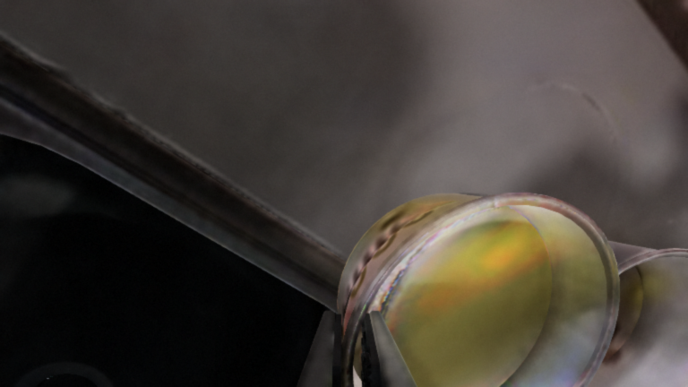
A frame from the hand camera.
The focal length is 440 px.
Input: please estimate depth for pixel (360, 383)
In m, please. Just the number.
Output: 0.170
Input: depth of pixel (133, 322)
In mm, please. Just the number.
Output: 343
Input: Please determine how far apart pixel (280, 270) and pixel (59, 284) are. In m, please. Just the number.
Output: 0.199
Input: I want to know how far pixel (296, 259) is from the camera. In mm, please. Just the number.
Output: 216
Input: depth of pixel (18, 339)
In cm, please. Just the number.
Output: 32.4
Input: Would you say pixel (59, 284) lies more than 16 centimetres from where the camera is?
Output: Yep.
